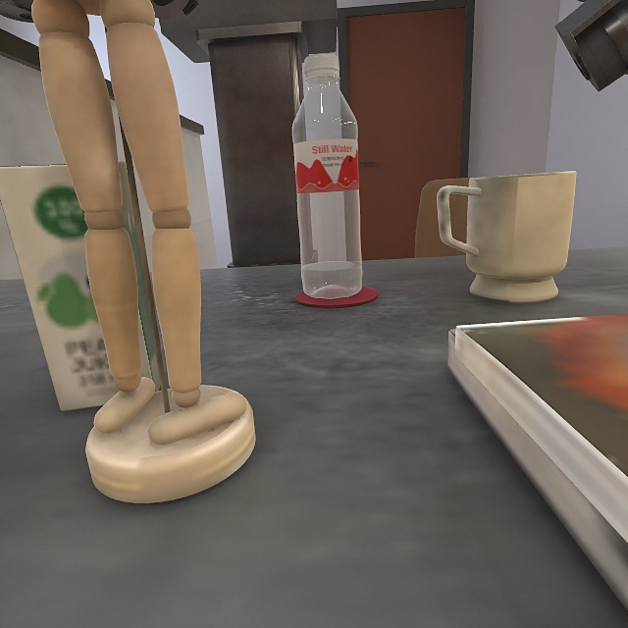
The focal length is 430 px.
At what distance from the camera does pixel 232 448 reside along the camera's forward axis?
0.172 meters

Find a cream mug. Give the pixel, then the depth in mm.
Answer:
(511,226), 364 mm

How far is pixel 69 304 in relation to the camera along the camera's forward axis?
0.222 m

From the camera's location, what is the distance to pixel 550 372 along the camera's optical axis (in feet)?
0.488

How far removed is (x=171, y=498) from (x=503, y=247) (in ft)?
1.081

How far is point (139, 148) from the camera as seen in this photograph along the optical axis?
0.476 ft

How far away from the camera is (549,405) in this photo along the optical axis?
0.129m

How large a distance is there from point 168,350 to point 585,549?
0.504 feet

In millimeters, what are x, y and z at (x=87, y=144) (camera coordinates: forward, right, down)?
(149, -79, -59)

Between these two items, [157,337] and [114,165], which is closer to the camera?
[114,165]

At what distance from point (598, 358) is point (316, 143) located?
29.6 cm

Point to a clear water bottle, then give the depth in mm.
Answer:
[324, 141], 378 mm

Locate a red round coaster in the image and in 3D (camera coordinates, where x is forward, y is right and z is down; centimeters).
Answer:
(370, 296), at (42.6, 5.6, -1.7)

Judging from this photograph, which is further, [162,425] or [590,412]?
[162,425]

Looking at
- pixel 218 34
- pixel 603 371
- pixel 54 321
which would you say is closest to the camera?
pixel 603 371

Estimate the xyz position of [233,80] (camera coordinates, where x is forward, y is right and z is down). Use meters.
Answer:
(0.682, -0.129, -0.371)

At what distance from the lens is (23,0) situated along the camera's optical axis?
691 mm

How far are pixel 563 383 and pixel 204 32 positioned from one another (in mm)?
726

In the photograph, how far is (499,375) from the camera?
161 millimetres

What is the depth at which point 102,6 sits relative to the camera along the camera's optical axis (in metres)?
0.133
